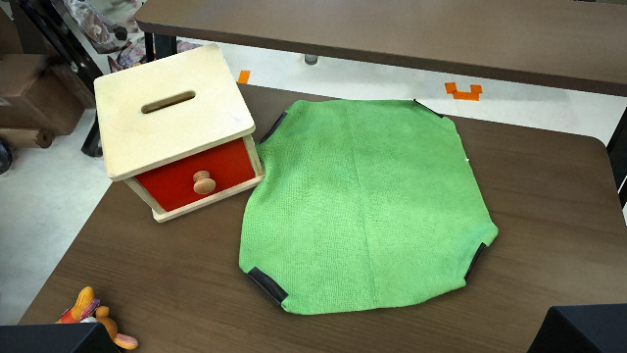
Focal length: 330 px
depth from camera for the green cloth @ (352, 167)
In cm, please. About 43.0 cm
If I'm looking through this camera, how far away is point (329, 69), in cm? About 159.8 cm
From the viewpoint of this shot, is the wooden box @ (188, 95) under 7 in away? Nope
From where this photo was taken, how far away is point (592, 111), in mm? About 1380 mm
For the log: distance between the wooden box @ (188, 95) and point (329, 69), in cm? About 132.0 cm
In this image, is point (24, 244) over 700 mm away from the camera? Yep
